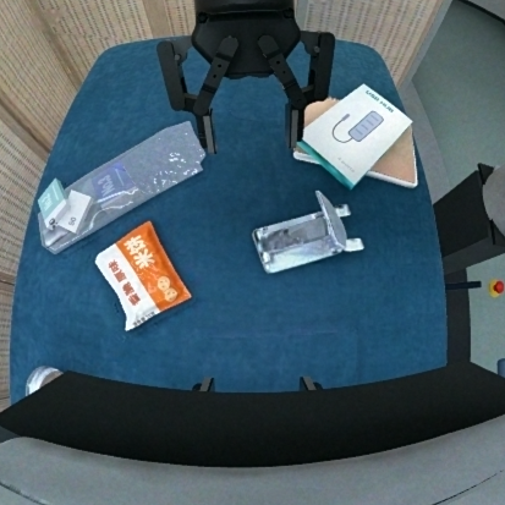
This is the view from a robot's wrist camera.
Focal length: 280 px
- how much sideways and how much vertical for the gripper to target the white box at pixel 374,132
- 0.194 m to the right, 0.287 m up.
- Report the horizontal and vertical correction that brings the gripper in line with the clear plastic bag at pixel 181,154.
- 0.109 m to the left, 0.248 m up.
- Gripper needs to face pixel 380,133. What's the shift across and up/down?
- 0.205 m to the right, 0.286 m up.
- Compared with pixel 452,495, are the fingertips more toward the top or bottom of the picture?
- Top.
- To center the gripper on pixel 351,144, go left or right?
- Right.
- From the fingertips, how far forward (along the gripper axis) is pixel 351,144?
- ~0.187 m.
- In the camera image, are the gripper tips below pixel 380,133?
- Yes.
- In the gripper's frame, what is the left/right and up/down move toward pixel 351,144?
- 0.148 m to the right, 0.259 m up.
